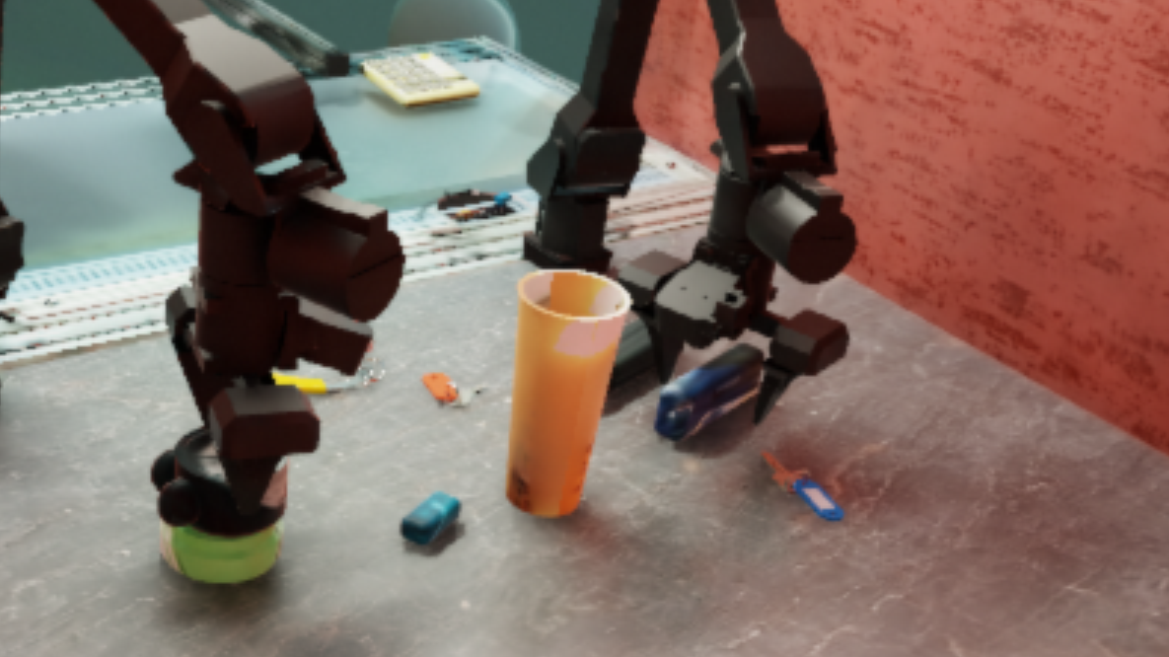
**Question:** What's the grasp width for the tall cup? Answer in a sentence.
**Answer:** Measured across, the tall cup comes to 0.07 m.

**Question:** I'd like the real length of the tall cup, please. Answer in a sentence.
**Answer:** Measured along its longest side, the tall cup is about 0.18 m.

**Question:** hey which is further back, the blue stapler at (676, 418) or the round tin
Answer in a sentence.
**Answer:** In terms of distance to the camera, between the blue stapler at (676, 418) and the round tin the larger belongs to the blue stapler.

